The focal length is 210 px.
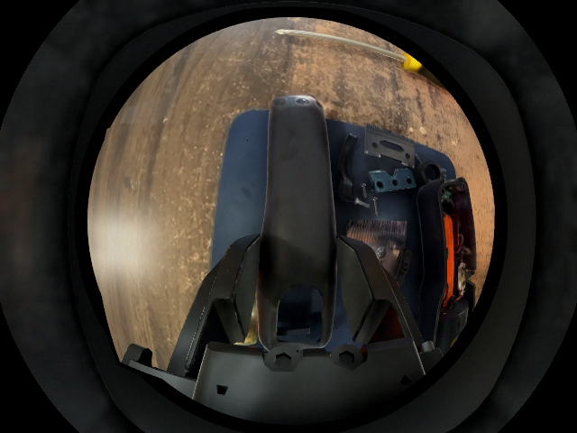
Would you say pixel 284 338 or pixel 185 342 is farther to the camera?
pixel 284 338

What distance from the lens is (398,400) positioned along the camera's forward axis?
0.030ft

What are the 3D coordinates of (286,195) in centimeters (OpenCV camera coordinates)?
(-0.1, -1.0, 9.5)

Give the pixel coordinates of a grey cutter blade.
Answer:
[372,133]

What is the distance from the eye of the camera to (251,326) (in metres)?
0.113

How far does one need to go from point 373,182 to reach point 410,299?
0.306ft

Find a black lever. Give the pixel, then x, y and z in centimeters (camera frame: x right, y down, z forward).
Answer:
(345, 188), at (3.3, -1.6, 11.7)

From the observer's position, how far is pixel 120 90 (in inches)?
0.40

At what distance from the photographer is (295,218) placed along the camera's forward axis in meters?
0.093

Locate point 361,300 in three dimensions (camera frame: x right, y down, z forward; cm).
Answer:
(2.5, 2.8, 6.3)

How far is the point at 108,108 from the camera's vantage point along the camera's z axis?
0.40 inches

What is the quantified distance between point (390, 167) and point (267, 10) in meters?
0.139

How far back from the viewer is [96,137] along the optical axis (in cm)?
1.0

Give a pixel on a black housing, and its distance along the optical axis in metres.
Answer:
(429,234), 0.111 metres

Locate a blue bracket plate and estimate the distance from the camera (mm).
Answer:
(380, 176), 120 mm

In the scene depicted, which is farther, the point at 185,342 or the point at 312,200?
the point at 312,200

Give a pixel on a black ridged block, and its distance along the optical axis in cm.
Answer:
(401, 271), 11.8 cm

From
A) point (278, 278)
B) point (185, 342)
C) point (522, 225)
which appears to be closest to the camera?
point (522, 225)

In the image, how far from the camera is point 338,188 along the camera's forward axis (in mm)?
125

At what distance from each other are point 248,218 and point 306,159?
0.049m

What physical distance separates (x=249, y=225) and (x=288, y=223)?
36 mm

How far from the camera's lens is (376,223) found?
0.124m
